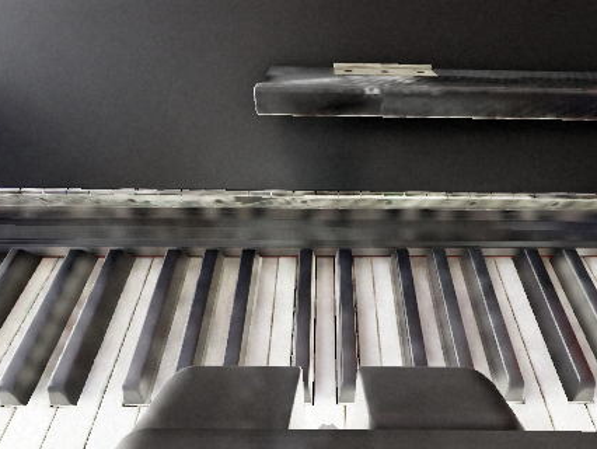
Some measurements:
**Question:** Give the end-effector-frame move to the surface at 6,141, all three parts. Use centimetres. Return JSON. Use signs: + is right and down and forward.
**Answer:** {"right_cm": -17.4, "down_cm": -12.9, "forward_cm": 6.0}

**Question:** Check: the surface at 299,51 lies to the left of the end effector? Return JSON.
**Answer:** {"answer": true}

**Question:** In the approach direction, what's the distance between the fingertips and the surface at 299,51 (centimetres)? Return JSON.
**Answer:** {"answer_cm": 6.4}

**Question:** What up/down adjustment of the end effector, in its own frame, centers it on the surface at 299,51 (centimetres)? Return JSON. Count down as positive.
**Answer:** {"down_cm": -17.3}

